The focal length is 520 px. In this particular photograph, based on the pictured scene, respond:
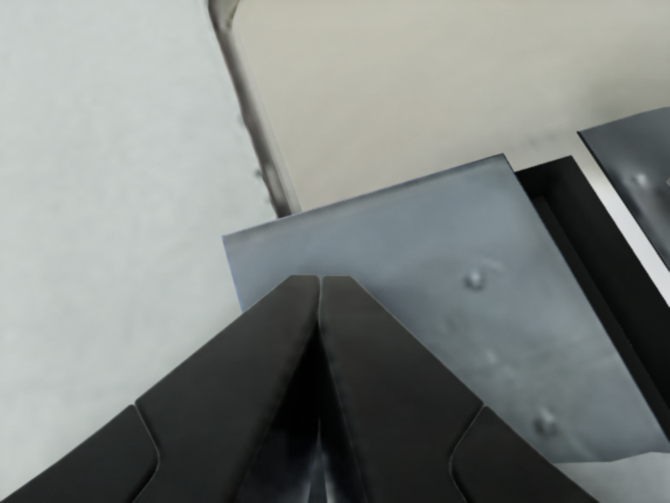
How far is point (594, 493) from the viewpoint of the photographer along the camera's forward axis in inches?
2.67

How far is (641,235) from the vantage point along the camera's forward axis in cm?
8.6

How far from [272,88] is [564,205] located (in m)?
0.06

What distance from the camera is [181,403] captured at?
39 millimetres

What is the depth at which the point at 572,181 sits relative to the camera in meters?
0.09

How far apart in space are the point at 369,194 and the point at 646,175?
0.05m

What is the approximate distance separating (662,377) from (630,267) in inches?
0.76

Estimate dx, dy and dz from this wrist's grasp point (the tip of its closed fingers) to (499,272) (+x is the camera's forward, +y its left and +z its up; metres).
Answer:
(0.009, -0.028, 0.005)

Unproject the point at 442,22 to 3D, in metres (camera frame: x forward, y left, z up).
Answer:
(0.106, -0.022, 0.047)

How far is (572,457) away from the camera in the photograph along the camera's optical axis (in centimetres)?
7.1

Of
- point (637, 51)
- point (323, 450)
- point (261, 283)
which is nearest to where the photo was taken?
point (323, 450)

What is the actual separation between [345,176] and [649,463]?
0.201 feet

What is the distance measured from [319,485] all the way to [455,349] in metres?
0.03

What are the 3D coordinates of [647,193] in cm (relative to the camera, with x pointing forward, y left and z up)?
(8.9, -5.3, 1.0)

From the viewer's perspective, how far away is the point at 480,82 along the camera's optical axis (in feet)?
0.33

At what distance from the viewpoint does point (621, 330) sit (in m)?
0.09

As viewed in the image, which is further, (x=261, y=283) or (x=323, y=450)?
(x=261, y=283)

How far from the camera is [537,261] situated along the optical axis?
0.08 meters

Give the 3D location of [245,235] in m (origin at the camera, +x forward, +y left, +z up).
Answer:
(0.085, 0.015, 0.003)

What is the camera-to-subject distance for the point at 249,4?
10.8 cm

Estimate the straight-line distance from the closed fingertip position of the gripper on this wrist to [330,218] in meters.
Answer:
0.02

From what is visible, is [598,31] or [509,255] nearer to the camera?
[509,255]

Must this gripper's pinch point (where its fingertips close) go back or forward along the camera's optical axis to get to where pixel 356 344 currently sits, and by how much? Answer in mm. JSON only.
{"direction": "back", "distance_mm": 25}

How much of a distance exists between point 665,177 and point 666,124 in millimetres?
12

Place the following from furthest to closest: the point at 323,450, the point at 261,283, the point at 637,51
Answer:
1. the point at 637,51
2. the point at 261,283
3. the point at 323,450

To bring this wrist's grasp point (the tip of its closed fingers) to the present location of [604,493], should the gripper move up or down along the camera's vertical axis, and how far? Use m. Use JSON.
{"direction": "down", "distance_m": 0.023}

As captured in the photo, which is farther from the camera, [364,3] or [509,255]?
[364,3]
